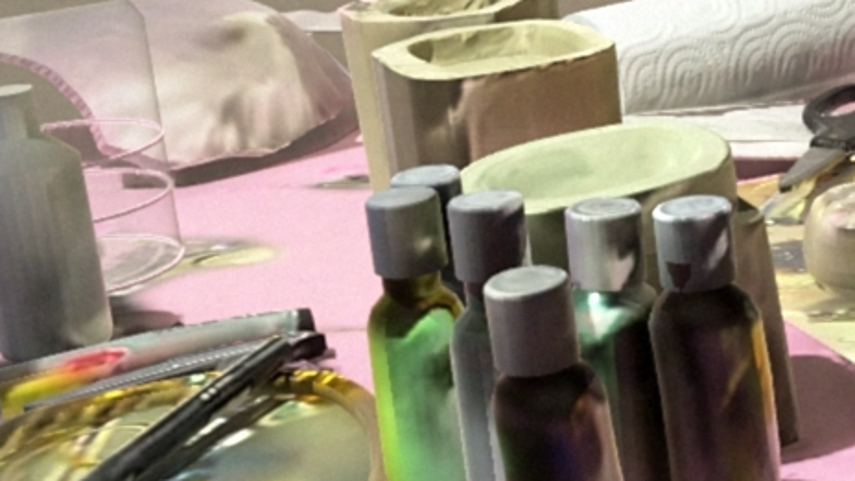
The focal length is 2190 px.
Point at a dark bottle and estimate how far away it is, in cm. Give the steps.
Location: (712, 441)
Endpoints: (663, 406), (771, 391)
Size in the image = sqrt((771 - 663)**2 + (406 - 391)**2) = 109 px
Actual size ~ 2.9 cm
Depth = focal length * actual size / size in the image = 2190 * 2.9 / 109 = 58.3 cm
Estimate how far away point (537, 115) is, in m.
0.764
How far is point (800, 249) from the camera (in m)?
0.826
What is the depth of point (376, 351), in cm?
59.1
